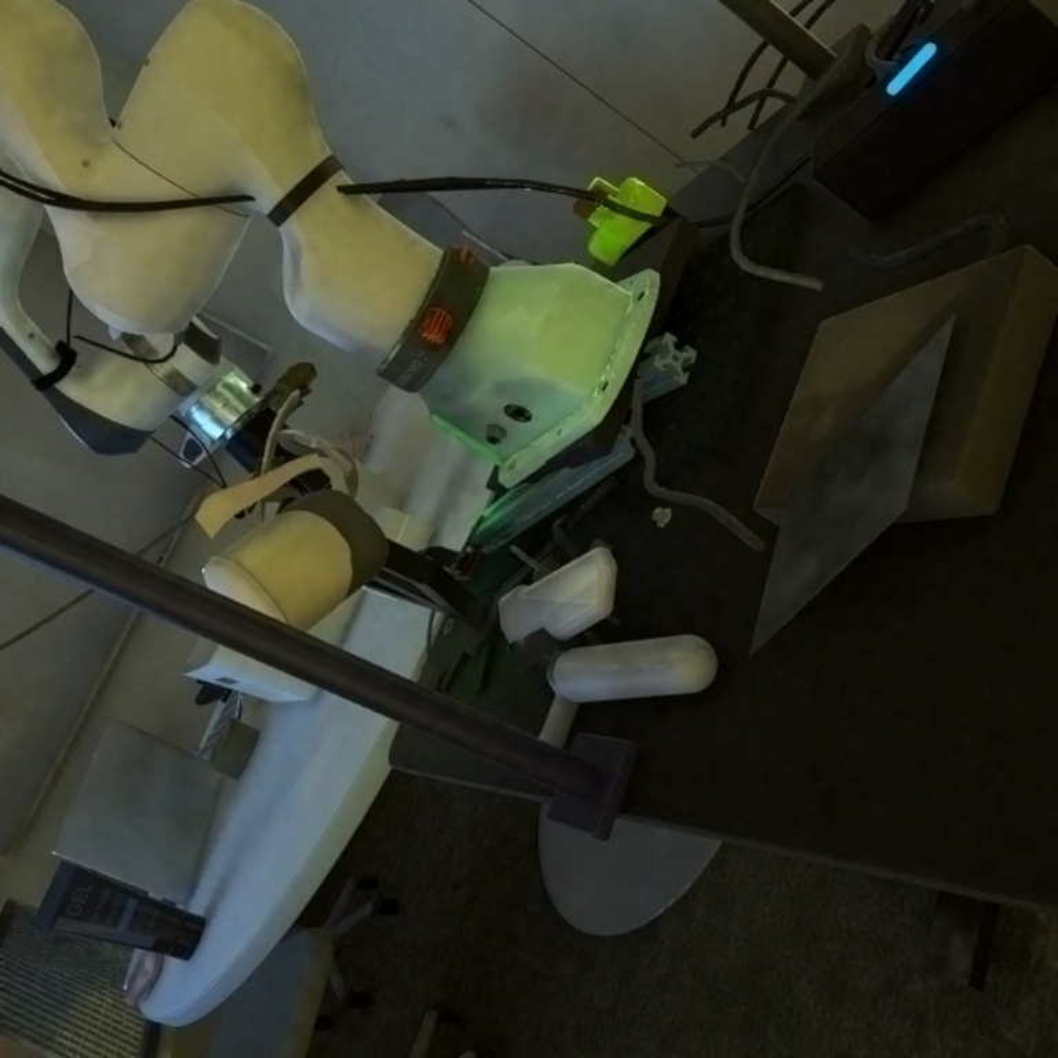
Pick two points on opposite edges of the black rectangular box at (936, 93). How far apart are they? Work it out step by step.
Real size ≈ 6.4 cm
Edges: (907, 55), (976, 145)
Apparent size = √((976 - 907)² + (145 - 55)²) = 113 px
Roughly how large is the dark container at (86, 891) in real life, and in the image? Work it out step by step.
Real size ≈ 17.9 cm
Edges: (46, 892), (174, 945)
Apparent size = √((174 - 46)² + (945 - 892)²) = 139 px
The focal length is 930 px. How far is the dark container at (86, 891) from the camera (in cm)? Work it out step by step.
Depth = focal length × real size / apparent size = 930 × 17.9 / 139 = 119.8 cm
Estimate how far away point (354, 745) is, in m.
1.077
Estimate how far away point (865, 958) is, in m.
1.222
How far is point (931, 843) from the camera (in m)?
0.337
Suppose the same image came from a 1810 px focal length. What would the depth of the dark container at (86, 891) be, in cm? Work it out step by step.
Depth = focal length × real size / apparent size = 1810 × 17.9 / 139 = 233.1 cm
